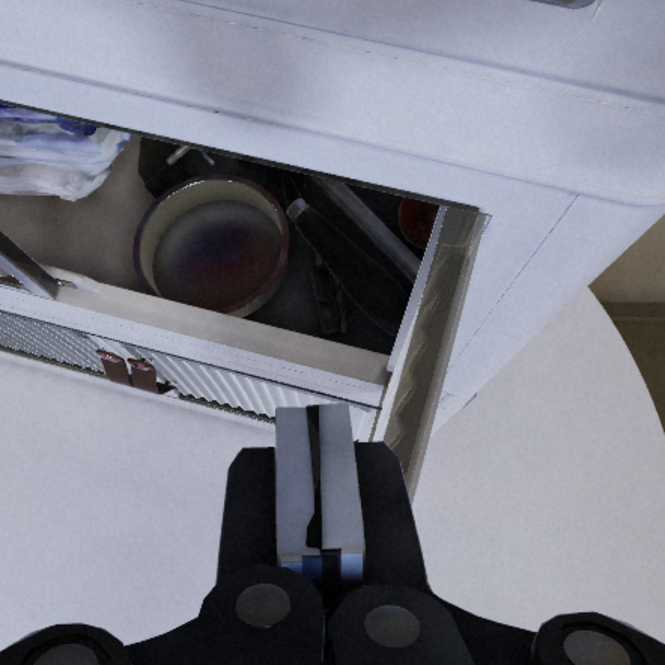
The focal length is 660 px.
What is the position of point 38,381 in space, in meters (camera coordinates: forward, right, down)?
(0.673, -0.305, 0.051)

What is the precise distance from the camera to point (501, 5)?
0.332ft

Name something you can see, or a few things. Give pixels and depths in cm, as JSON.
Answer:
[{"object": "round pot", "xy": [178, 235], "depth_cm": 41.4}, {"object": "black utensil", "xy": [349, 267], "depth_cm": 37.6}]

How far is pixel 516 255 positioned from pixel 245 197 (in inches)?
10.54

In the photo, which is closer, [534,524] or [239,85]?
[239,85]

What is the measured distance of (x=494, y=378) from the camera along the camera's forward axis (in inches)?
26.58

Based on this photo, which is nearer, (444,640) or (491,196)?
(444,640)

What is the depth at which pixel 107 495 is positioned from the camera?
0.64 m

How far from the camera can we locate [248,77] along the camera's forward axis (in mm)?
133

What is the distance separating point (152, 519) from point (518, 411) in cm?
37.8

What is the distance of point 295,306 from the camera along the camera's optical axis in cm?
40.5

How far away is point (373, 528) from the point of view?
80 millimetres

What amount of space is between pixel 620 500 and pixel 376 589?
2.131ft

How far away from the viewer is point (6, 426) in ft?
2.16

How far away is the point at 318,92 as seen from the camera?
13.1 cm

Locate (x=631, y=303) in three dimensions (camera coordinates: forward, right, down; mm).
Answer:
(1368, 601, -56)

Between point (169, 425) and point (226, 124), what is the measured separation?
21.60 inches

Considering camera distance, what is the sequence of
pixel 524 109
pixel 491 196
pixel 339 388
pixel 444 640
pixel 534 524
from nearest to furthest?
pixel 444 640
pixel 524 109
pixel 491 196
pixel 339 388
pixel 534 524
